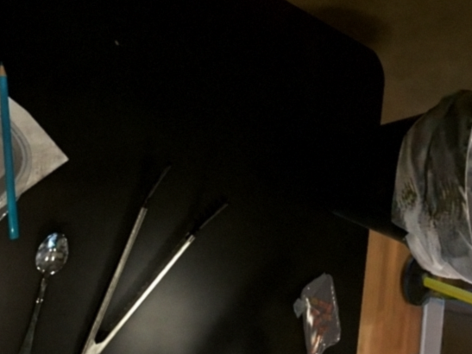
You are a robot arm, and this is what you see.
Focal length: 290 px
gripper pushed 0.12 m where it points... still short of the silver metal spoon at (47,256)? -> Yes.
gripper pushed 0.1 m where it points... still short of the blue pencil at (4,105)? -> Yes.
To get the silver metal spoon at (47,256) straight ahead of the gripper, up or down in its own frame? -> Down.
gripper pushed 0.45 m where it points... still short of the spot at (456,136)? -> No.
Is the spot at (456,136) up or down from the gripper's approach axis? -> Up.
